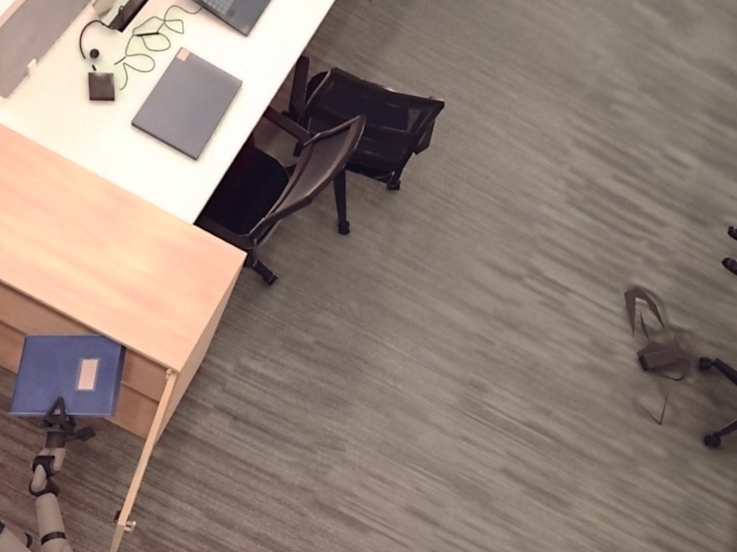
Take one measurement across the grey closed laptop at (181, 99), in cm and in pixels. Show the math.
Actual span ≈ 24.3 cm
Edge pixels: (155, 84), (220, 122)
Apparent span = √((220 − 155)² + (122 − 84)²) = 75 px
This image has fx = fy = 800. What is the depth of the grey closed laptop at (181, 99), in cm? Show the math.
Depth = focal length × actual span ÷ apparent span = 800 × 24.3 ÷ 75 = 259.2 cm
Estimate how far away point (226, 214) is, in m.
2.886
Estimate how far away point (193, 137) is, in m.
2.575
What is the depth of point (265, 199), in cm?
295.1
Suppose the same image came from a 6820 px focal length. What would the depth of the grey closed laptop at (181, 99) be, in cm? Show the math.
Depth = focal length × actual span ÷ apparent span = 6820 × 24.3 ÷ 75 = 2209.7 cm
